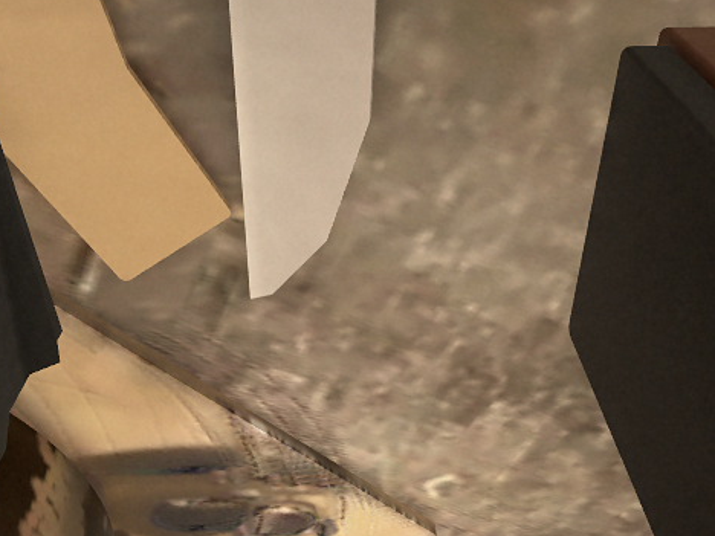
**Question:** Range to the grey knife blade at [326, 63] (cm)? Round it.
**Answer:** 12

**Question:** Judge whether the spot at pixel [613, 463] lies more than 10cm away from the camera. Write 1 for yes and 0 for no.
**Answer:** 1

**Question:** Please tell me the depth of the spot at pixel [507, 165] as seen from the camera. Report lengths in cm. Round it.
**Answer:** 13

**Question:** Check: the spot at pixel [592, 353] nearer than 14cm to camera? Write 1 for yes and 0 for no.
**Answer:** 1

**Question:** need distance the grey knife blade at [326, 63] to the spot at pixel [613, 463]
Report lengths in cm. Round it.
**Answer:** 11

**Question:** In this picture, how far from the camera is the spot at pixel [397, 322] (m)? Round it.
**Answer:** 0.15

